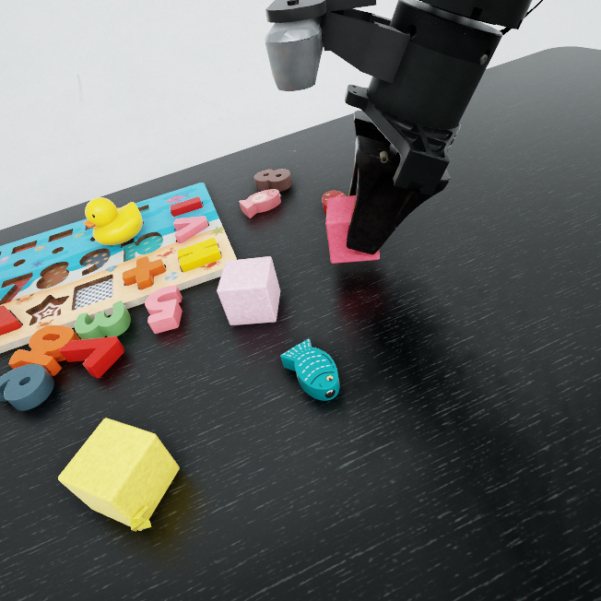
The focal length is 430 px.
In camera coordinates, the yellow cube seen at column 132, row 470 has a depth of 19.2 cm.
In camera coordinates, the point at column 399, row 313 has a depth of 28.4 cm.
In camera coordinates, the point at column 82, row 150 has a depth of 49.9 cm.
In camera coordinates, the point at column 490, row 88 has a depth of 56.0 cm.
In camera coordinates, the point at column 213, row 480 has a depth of 21.8 cm.
